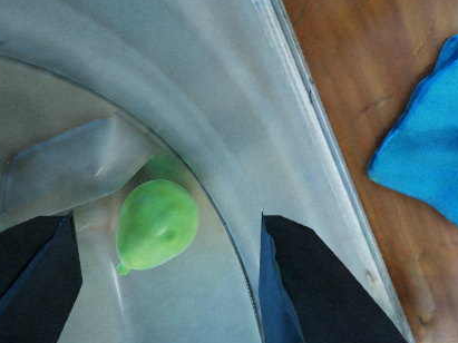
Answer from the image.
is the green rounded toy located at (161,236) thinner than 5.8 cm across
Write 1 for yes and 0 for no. 1
